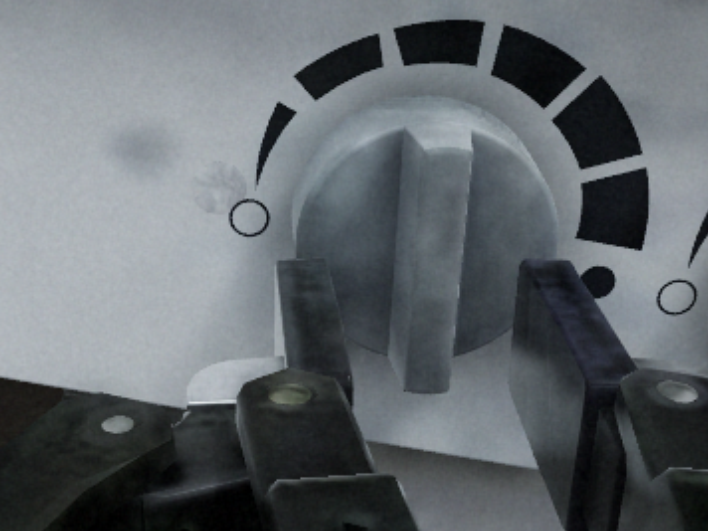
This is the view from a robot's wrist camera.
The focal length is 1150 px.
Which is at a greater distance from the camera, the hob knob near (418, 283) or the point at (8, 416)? Farther: the point at (8, 416)
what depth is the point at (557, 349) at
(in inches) Somewhere near 5.7 inches.
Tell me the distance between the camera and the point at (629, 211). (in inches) Its depth is about 7.4 inches.
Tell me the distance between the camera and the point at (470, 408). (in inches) It's about 7.9 inches away.
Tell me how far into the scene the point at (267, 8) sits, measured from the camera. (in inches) The camera is 6.7 inches from the point at (267, 8).
